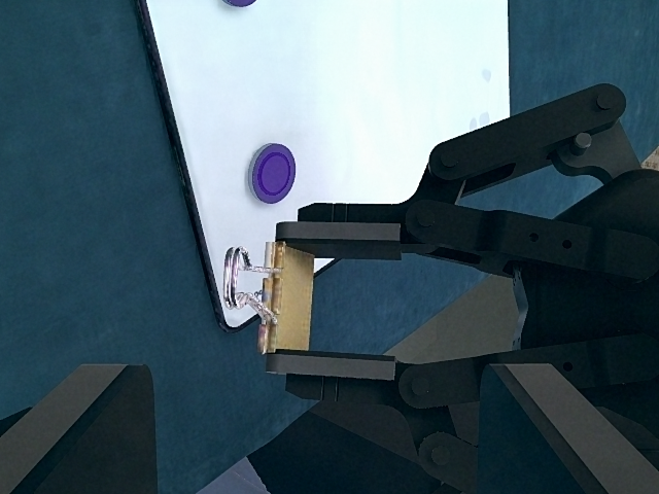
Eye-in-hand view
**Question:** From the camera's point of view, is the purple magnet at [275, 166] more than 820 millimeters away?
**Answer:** no

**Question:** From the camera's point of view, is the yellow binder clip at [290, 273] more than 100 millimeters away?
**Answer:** yes

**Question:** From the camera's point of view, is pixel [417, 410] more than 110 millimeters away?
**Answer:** yes

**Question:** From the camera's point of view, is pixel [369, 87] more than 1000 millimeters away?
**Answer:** no

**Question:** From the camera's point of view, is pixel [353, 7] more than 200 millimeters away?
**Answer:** yes

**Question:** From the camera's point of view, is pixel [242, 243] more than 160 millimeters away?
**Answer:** yes

